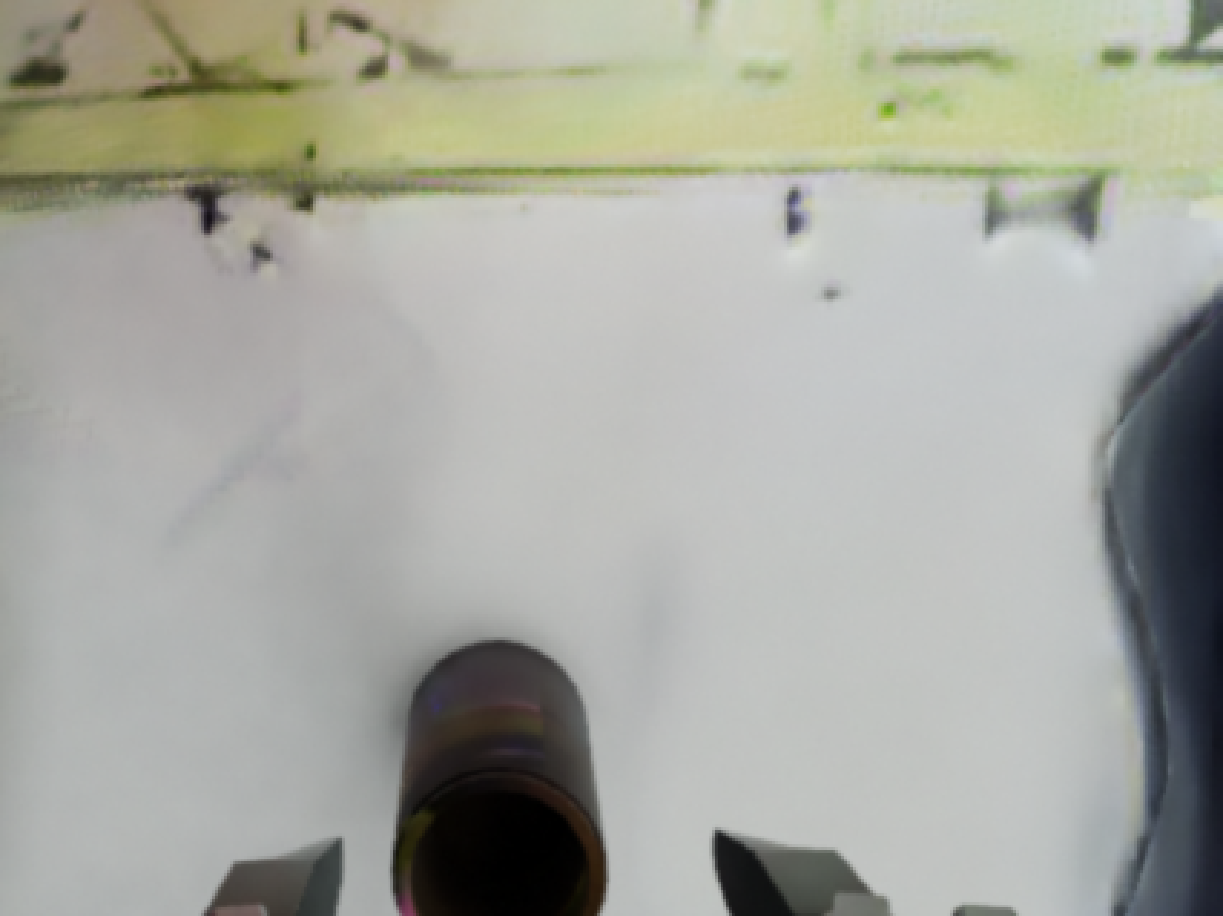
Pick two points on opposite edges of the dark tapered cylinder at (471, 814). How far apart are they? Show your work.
True span ≈ 4.5 cm
Edges: (396, 823), (597, 800)
Apparent span = √((597 - 396)² + (823 - 800)²) = 202 px
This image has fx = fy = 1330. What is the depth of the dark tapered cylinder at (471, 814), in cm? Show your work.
Depth = focal length × true span / apparent span = 1330 × 4.5 / 202 = 29.6 cm
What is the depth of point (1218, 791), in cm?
43.2
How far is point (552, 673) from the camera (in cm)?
41.3
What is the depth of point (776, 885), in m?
0.177
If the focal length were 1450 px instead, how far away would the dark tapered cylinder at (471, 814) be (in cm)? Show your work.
Depth = focal length × true span / apparent span = 1450 × 4.5 / 202 = 32.3 cm
